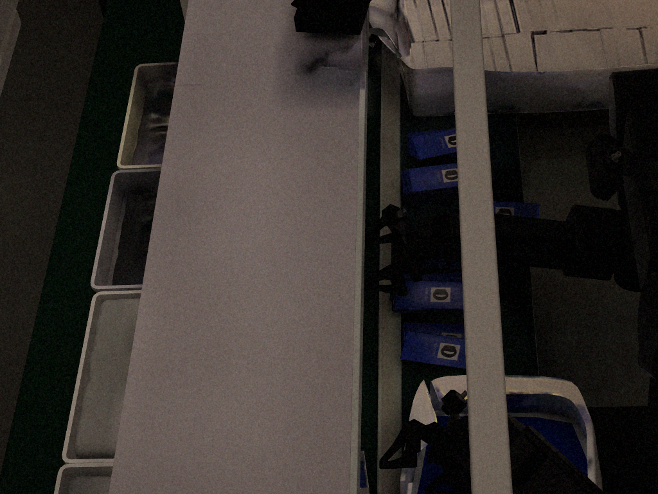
<question>Which object has the greater depth, pixel (132, 336) or pixel (600, 319)?</question>
<answer>Pixel (600, 319)</answer>
<question>distance pixel (528, 198) and pixel (600, 319)</question>
<answer>1.4 feet</answer>
<question>Which would the camera see as farther away: pixel (29, 411) or pixel (528, 198)?</question>
<answer>Pixel (528, 198)</answer>
<question>Taking depth into account, what's the distance between pixel (35, 386) and pixel (590, 249)?</question>
<answer>3.2 feet</answer>
<question>What is the distance between pixel (407, 184) and pixel (29, 411), measured point to point?</question>
<answer>2.6 feet</answer>
<question>Find the distance between pixel (35, 386) and the camera.</question>
<answer>7.5 feet</answer>
